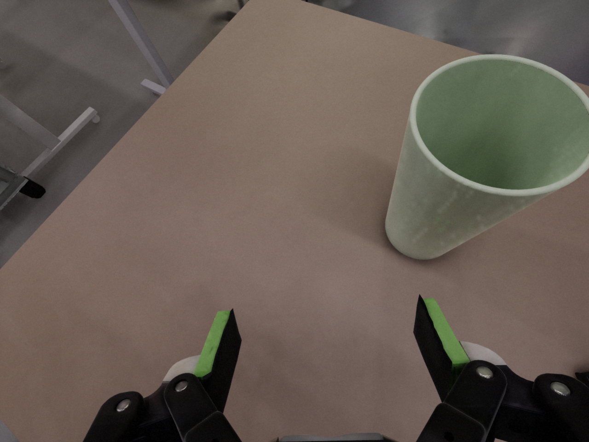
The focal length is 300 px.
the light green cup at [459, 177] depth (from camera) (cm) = 14.4
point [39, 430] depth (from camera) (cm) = 27.2
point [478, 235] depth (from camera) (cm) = 29.1
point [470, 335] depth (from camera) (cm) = 26.0
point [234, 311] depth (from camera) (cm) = 29.1
